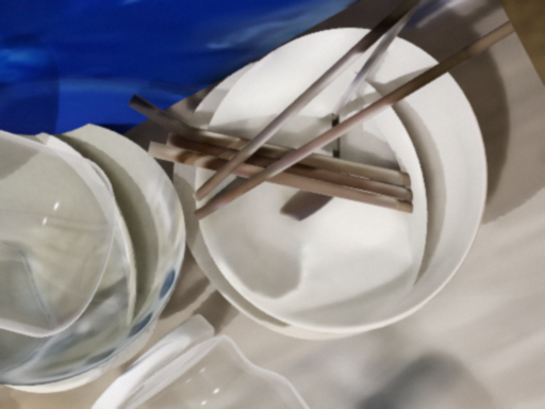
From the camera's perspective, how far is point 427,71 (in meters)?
0.838

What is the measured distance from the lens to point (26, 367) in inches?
35.14

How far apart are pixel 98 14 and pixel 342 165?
17.4 cm

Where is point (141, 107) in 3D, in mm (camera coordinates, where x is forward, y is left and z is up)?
(876, 78, 58)

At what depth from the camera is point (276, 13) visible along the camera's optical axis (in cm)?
87.5

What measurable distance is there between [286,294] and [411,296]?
0.078 m

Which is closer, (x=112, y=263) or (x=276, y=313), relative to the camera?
(x=276, y=313)

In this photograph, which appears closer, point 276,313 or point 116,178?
point 276,313

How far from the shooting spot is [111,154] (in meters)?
0.923

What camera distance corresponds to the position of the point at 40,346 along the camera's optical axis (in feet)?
3.007

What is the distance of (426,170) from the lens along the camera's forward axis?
35.19 inches

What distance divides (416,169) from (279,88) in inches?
3.85

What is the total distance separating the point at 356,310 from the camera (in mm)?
868

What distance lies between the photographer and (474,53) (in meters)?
0.830

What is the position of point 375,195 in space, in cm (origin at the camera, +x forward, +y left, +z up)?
(89.0, -6.2, 0.5)

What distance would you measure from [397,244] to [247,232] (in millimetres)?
92
